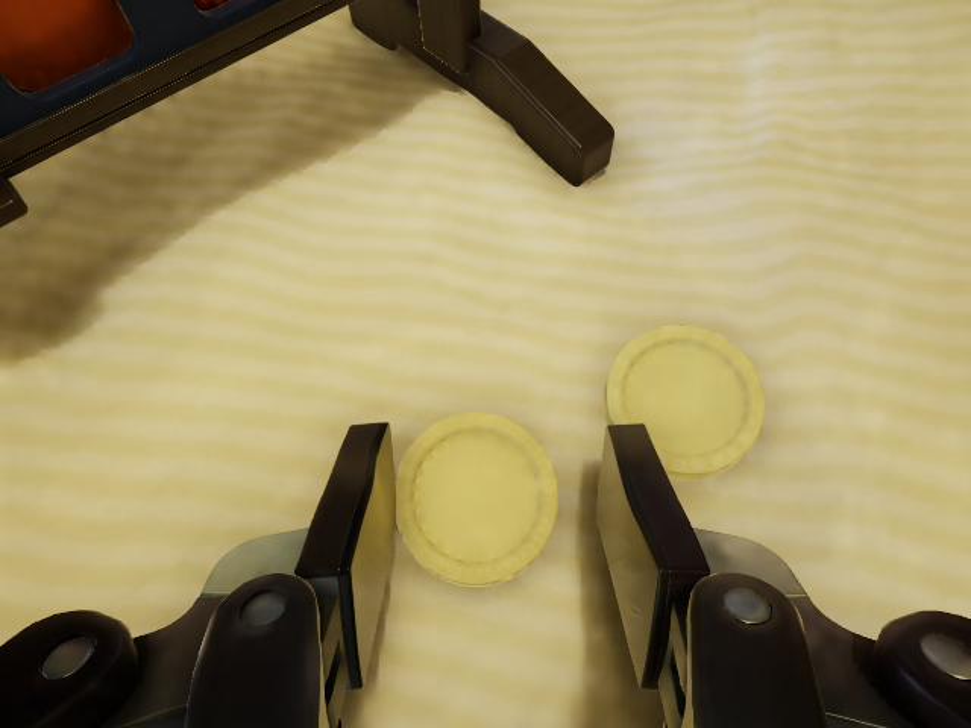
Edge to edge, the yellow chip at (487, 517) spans 3.0cm.
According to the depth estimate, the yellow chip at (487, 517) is 11.5cm from the camera.
